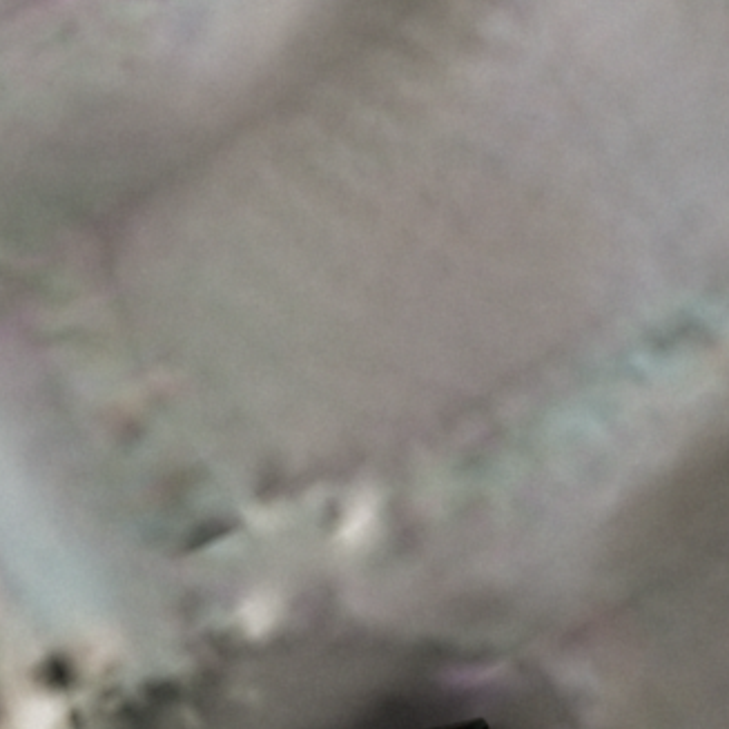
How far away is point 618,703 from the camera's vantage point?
5.38 inches

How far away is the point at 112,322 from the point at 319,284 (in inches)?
0.73

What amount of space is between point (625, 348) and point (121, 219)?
0.047m

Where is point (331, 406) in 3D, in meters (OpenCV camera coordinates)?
(-0.003, 0.004, 0.140)

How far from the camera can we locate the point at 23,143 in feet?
0.449

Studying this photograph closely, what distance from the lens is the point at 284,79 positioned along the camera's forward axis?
141 mm

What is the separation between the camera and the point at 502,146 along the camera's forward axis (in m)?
0.141

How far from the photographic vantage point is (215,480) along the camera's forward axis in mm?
139

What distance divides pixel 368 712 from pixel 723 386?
0.132 feet

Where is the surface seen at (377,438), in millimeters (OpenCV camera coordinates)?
(1, 6, 140)

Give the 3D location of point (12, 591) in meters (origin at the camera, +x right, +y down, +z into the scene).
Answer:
(-0.031, 0.020, 0.140)

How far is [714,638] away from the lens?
136 mm

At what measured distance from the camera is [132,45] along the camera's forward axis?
0.447 feet

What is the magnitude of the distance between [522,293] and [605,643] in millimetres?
31

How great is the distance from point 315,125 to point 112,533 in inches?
1.59

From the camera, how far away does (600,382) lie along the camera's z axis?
0.445 ft

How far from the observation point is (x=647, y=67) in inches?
5.37
